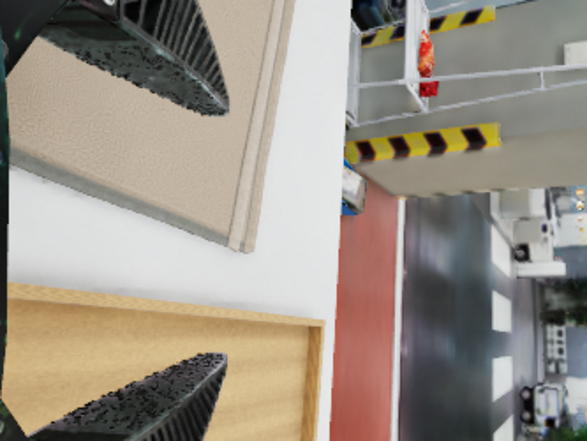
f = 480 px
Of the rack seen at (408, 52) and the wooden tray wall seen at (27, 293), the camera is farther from the rack.
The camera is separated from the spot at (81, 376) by 0.35 metres.
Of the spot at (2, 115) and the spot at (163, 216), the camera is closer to the spot at (2, 115).
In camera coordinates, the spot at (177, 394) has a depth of 0.15 metres.
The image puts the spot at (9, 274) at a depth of 0.32 metres.
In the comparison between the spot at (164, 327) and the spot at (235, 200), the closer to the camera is the spot at (164, 327).
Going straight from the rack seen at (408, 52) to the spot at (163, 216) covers 1.82 metres.
